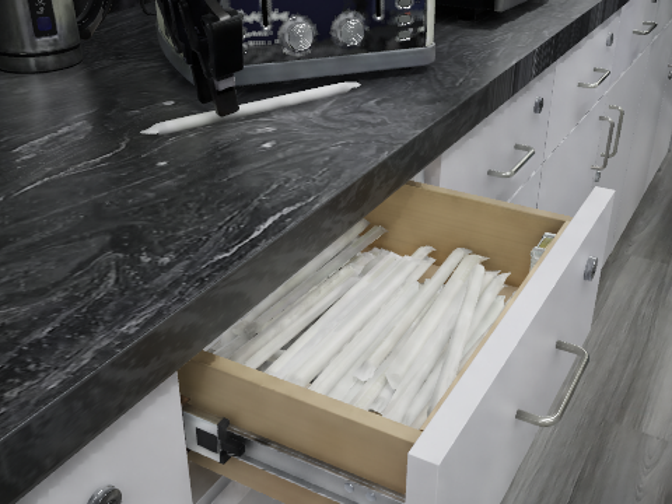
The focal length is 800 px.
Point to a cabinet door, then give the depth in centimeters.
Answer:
(564, 185), 139.2 centimeters

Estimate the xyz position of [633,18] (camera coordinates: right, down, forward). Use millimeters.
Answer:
(588, -461, 1579)

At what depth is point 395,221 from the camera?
83.0 cm

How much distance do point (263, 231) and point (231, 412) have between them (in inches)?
5.01

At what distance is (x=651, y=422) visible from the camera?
167.9cm

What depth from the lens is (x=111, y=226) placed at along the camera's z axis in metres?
0.569

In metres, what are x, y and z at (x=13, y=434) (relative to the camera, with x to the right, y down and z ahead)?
(-0.154, 0.087, 0.382)

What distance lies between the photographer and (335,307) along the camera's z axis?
0.705 meters

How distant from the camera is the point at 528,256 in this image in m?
0.769

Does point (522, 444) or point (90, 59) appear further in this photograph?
point (90, 59)

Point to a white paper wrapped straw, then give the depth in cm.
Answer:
[258,108], 77.7 cm

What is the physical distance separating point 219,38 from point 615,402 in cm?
138.3

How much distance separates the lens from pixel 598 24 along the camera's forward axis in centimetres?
127.3

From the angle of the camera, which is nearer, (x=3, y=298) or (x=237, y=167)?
(x=3, y=298)

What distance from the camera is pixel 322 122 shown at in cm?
75.9

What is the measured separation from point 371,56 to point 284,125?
171 millimetres

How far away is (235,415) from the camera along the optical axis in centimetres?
55.2

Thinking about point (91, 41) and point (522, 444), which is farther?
point (91, 41)

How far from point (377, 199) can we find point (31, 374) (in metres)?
0.349
